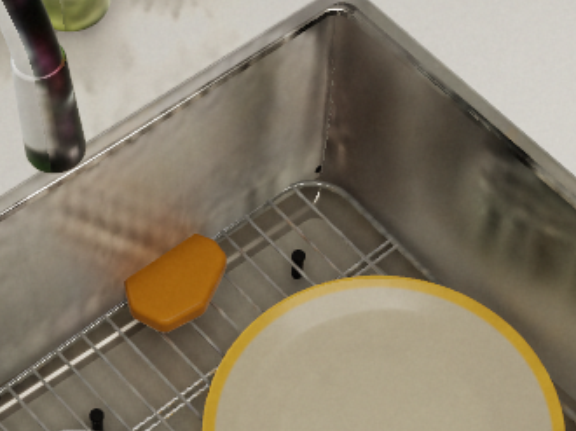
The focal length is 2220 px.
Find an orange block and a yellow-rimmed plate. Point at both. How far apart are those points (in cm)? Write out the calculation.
Orange block: pixel (154, 297), depth ≈ 171.1 cm
Yellow-rimmed plate: pixel (327, 423), depth ≈ 168.4 cm
Offset across the image ≈ 16.4 cm
Depth offset = 171.1 - 168.4 = 2.7 cm
Total distance = sqrt(offset across the image^2 + depth offset^2) = sqrt(16.4^2 + 2.7^2) = 16.6 cm
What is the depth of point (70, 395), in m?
1.726
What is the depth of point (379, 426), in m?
1.685
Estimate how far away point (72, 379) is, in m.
1.733
